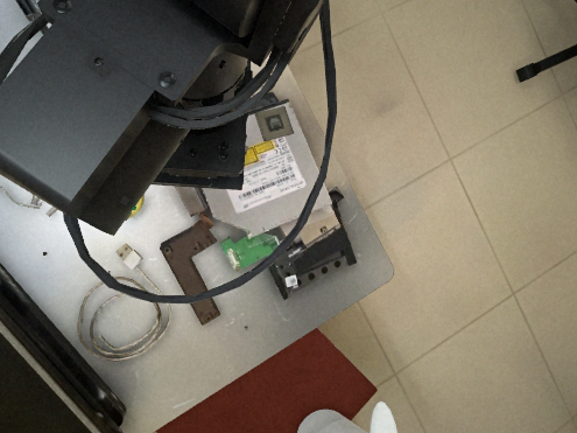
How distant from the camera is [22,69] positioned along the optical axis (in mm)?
125

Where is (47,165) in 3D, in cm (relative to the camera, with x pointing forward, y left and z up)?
(12.5, 7.4, 1.6)

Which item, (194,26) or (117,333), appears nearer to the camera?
(194,26)

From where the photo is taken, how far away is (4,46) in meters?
0.419

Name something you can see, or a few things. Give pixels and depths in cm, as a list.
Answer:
- office chair [542, 64]: 131.9 cm
- small green circuit board [236, 255]: 44.7 cm
- white usb cable [78, 328]: 42.3 cm
- grey-brown rectangular block [192, 202]: 43.6 cm

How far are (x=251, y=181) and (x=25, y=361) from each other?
0.271 meters

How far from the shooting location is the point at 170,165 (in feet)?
0.831

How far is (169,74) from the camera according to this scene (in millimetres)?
136

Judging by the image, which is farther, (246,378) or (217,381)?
(246,378)

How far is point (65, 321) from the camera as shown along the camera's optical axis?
0.431 meters

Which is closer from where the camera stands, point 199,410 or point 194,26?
point 194,26

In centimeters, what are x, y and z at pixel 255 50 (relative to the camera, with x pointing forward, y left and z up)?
(14.3, 1.1, 5.7)

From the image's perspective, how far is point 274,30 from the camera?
4.99 inches

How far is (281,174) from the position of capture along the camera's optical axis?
451 millimetres

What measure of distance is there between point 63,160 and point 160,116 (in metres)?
0.036

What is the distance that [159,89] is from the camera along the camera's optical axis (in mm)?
135

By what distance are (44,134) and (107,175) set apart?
0.086 feet

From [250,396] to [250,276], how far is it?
0.579m
